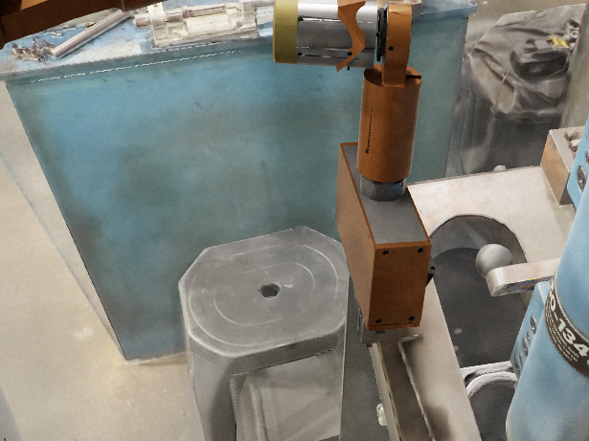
Query: What distance is there between the hex key at pixel (x=408, y=369) and pixel (x=172, y=14)? Tell me briefly.
Result: Looks like 0.74 m.
Query: Give me the depth of pixel (x=179, y=333). Tell me briefly.
Result: Roughly 1.91 m from the viewpoint.
Query: Looking at this photo, what's the depth of pixel (x=171, y=136)? Answer in a sentence.
Result: It's about 1.44 m away.
Query: Estimate how far from the lens the whitish fixture at pixel (x=211, y=29) is. Tell me briefly.
Result: Around 1.29 m.
Query: distance camera the hex key at pixel (x=408, y=369)
Tell me briefly.
Result: Around 0.79 m.
Query: Depth to the grey plastic stool at pixel (x=311, y=311), please. Answer in a sentence.
Result: It's about 1.49 m away.
Query: Need to know if pixel (x=218, y=241) is further from the camera than the metal bar at pixel (x=108, y=20). Return a boolean.
Result: True
